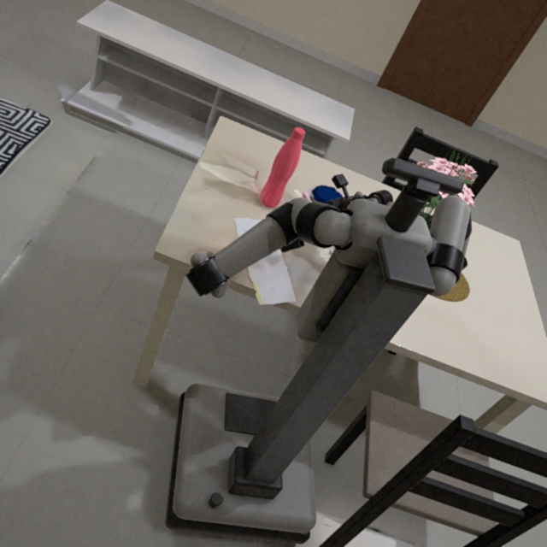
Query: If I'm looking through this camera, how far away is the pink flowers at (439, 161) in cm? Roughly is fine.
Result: 183 cm.
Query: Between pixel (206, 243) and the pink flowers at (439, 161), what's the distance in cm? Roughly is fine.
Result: 80 cm.
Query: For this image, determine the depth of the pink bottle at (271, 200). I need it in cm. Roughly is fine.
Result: 190 cm.
